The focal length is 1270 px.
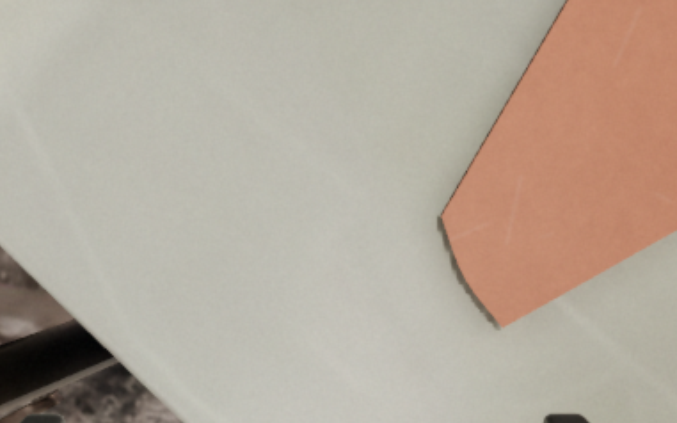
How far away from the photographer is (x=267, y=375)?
28.6cm

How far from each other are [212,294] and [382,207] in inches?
1.70

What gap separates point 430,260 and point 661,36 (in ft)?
0.220

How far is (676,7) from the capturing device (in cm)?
25.6

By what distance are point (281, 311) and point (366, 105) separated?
0.050 m

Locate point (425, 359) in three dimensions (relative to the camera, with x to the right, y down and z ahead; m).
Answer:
(0.019, 0.033, 0.282)

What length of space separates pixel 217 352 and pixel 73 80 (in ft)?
0.225

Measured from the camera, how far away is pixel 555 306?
277 mm

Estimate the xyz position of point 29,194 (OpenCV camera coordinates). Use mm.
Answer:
(-69, -4, 279)

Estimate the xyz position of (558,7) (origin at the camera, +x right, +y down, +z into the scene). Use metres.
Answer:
(0.045, -0.042, 0.260)

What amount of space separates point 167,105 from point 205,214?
0.083 ft

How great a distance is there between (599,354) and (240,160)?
3.51 inches

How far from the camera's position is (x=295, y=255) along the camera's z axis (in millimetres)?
278

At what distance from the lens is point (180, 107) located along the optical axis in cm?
27.1

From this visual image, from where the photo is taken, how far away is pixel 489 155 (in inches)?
10.48

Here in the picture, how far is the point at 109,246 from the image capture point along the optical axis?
28.1 cm

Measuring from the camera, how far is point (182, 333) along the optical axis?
285 mm

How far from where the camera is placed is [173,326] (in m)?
0.284
